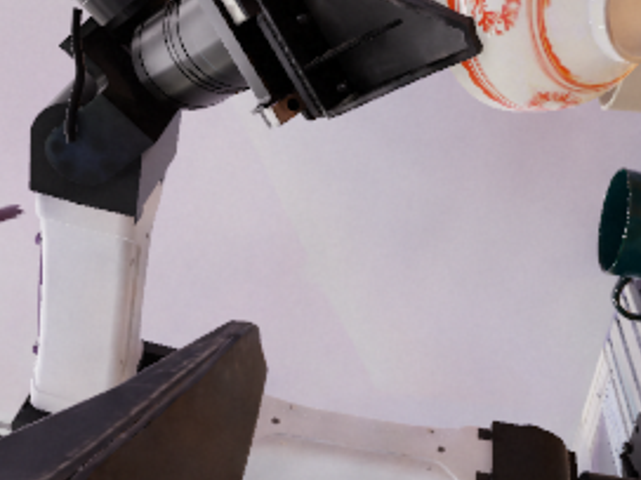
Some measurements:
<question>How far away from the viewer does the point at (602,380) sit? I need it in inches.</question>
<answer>approx. 35.1 in</answer>
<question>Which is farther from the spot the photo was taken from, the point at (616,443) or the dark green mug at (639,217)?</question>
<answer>the point at (616,443)</answer>
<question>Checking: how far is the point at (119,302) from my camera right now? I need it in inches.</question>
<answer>approx. 20.8 in</answer>
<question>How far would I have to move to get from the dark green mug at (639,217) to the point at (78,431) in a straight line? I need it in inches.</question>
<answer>approx. 22.3 in</answer>
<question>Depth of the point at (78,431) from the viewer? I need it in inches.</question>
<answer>approx. 4.0 in</answer>
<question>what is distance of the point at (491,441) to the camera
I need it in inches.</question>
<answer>approx. 23.9 in</answer>
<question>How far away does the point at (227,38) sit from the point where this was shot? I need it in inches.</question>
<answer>approx. 13.8 in</answer>
